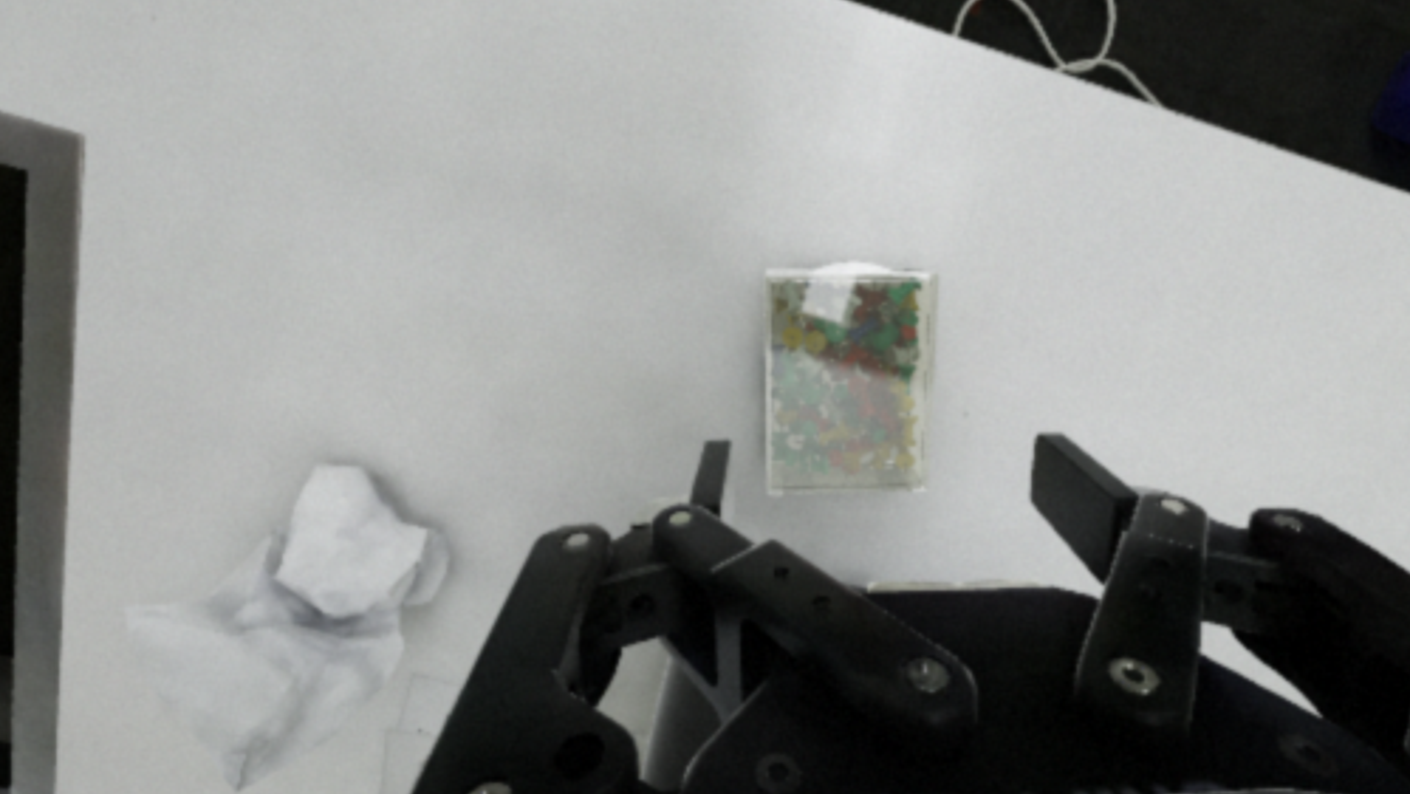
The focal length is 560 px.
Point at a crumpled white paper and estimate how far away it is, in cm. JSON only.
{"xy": [292, 679], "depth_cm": 19.5}
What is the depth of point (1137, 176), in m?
0.233
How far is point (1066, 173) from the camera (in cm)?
23.2
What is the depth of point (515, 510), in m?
0.256
